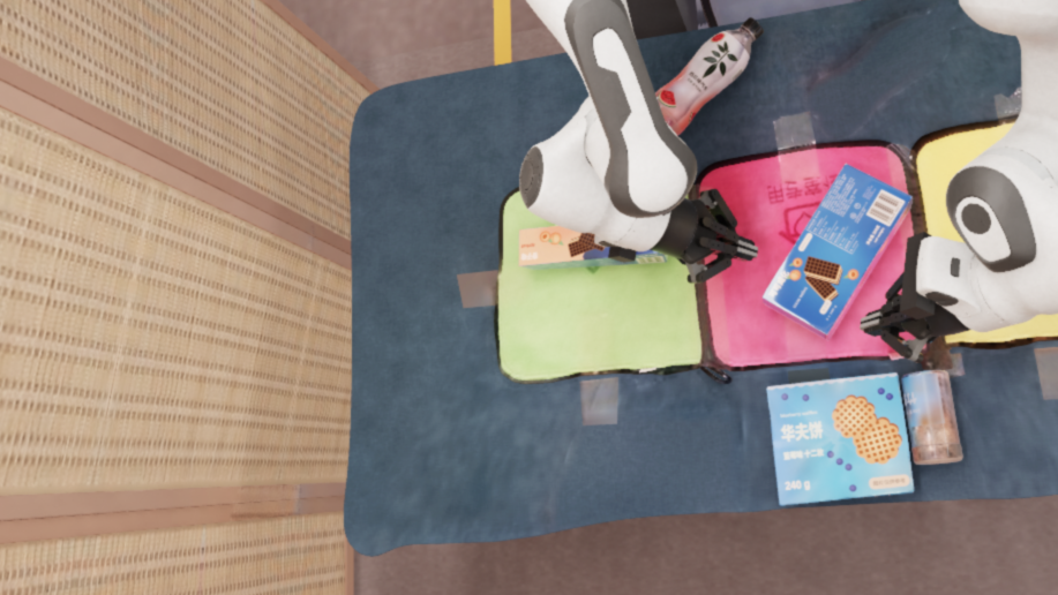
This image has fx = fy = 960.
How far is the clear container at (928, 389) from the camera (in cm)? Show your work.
Real size ≈ 9.0 cm
Opposite edges: (923, 371), (936, 444)
Size in the image = √((936 − 923)² + (444 − 371)²) = 74 px
Depth = focal length × real size ÷ size in the image = 960 × 9.0 ÷ 74 = 116.8 cm
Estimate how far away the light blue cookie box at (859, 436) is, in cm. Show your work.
Real size ≈ 16.4 cm
Opposite edges: (773, 446), (906, 432)
Size in the image = √((906 − 773)² + (446 − 432)²) = 134 px
Depth = focal length × real size ÷ size in the image = 960 × 16.4 ÷ 134 = 117.5 cm
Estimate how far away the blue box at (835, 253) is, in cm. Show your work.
Real size ≈ 21.8 cm
Opposite edges: (793, 321), (880, 181)
Size in the image = √((880 − 793)² + (321 − 181)²) = 165 px
Depth = focal length × real size ÷ size in the image = 960 × 21.8 ÷ 165 = 126.8 cm
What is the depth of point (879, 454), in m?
1.19
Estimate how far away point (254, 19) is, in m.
1.88
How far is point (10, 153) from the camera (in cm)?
124.6
